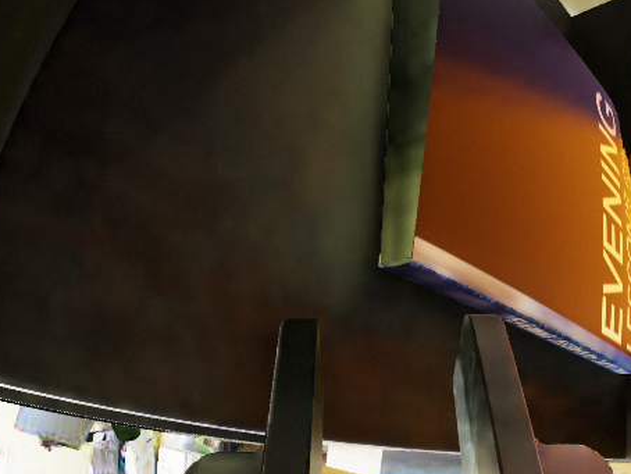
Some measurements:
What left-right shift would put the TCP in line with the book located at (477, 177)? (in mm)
right by 32
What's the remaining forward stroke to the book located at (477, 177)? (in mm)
76
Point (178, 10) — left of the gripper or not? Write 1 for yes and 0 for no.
1
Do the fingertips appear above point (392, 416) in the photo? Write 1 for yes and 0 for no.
1
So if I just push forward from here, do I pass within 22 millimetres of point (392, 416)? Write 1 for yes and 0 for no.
0
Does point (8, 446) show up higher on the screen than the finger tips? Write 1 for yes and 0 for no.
0
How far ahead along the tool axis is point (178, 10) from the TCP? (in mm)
65
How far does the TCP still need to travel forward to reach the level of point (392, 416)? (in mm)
15
